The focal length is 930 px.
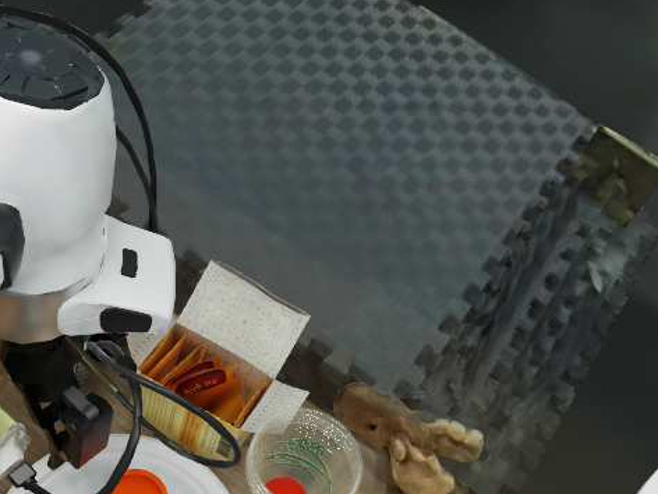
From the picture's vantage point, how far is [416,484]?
759 millimetres

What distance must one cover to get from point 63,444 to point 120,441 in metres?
0.217

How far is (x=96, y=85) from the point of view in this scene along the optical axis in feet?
1.464

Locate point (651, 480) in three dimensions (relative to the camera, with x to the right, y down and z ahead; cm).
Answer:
(21.8, 15.8, 62.4)

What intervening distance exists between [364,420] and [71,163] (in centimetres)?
41.8

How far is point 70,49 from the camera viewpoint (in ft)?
1.487

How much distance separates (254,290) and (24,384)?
1.072 feet

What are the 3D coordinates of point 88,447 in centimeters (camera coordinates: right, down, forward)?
(-16.1, 13.4, 61.3)

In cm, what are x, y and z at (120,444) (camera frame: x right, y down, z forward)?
(-19.3, 18.2, 84.8)

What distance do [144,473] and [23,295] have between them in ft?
0.919

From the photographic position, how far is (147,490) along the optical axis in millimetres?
734

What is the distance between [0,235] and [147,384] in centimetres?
10.3

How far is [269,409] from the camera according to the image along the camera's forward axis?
84.0 centimetres

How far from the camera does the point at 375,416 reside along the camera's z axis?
78.3 cm

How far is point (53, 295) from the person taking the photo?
511mm

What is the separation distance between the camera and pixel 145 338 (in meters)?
0.846

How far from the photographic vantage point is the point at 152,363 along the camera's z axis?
0.859 metres
